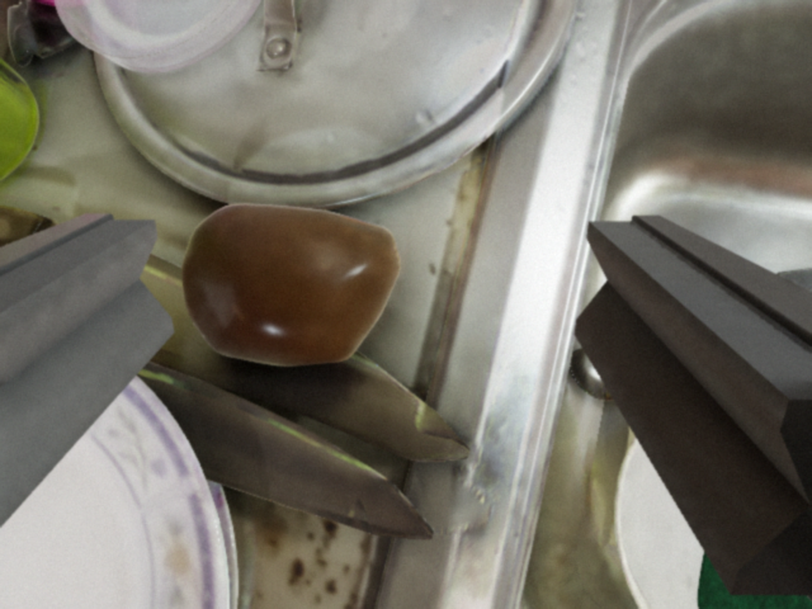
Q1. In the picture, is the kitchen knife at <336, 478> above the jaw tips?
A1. No.

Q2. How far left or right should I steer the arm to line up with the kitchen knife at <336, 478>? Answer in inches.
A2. Left: 0.8 inches.

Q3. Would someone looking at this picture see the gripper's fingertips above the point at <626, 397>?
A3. Yes.

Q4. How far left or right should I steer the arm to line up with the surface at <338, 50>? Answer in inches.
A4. Left: 1.0 inches.

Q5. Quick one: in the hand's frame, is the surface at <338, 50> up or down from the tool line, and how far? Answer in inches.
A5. Up: 1.6 inches.

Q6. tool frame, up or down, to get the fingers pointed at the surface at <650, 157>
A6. Down.

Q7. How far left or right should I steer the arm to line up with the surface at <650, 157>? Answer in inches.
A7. Right: 6.7 inches.

